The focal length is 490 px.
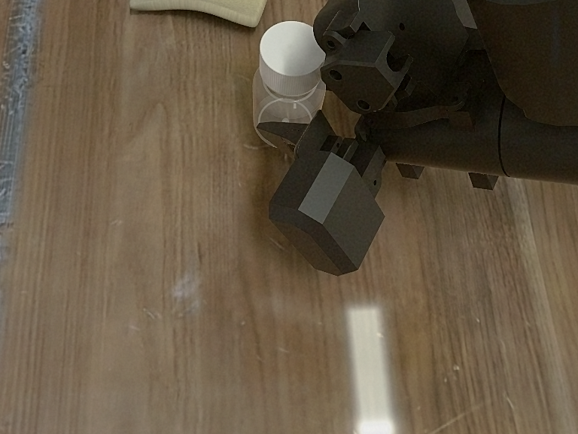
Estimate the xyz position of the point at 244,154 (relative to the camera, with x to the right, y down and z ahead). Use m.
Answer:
(-0.031, -0.045, 0.349)

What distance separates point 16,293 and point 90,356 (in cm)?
6.4

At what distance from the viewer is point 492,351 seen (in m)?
0.309

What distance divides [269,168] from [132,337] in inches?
5.63

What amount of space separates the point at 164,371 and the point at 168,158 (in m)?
0.143

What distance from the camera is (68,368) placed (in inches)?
11.67

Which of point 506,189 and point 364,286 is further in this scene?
point 506,189

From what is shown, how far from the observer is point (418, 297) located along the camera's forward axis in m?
0.319

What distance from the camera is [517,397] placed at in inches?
11.82

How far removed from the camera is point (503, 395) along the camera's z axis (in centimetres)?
30.0

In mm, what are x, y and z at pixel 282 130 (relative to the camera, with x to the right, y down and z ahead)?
(-4, -51, 292)

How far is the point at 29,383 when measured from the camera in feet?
0.961

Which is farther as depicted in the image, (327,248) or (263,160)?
(263,160)

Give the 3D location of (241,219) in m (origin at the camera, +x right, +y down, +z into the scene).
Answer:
(-0.032, 0.002, 0.333)

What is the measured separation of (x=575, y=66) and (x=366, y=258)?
19.7 centimetres

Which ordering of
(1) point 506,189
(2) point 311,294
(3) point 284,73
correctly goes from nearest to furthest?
(3) point 284,73 < (2) point 311,294 < (1) point 506,189

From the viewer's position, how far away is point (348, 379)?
300 millimetres

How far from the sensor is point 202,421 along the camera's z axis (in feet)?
0.948

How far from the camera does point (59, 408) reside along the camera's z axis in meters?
0.289

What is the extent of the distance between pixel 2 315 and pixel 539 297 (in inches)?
13.47

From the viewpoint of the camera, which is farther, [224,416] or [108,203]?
[108,203]

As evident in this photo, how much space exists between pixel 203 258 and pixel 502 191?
21.2 cm

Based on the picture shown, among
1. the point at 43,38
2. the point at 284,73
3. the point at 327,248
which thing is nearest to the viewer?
the point at 327,248
